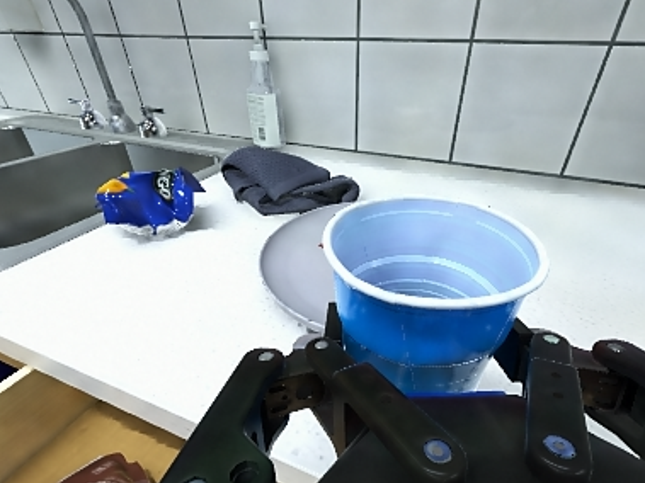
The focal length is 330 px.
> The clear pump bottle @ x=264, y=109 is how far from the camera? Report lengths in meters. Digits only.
0.737
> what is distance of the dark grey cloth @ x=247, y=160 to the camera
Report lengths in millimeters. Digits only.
517
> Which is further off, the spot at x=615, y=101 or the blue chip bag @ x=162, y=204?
spot at x=615, y=101
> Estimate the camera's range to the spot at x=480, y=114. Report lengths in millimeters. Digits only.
612
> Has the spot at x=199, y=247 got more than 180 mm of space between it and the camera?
yep
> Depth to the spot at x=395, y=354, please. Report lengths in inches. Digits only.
4.2
